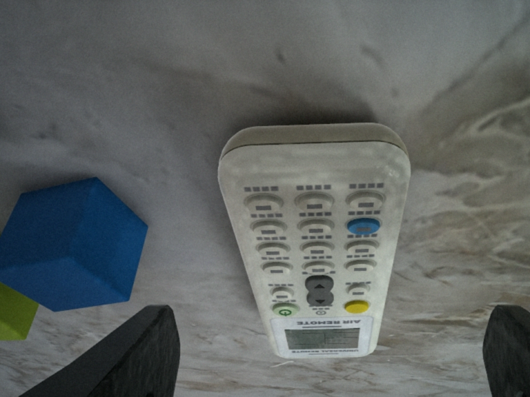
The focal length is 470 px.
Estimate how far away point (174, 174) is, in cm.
14.5
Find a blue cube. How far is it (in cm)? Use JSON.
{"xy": [45, 254], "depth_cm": 13.0}
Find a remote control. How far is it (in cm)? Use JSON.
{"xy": [344, 208], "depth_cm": 11.7}
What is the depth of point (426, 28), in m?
0.104
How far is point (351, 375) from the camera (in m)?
0.306
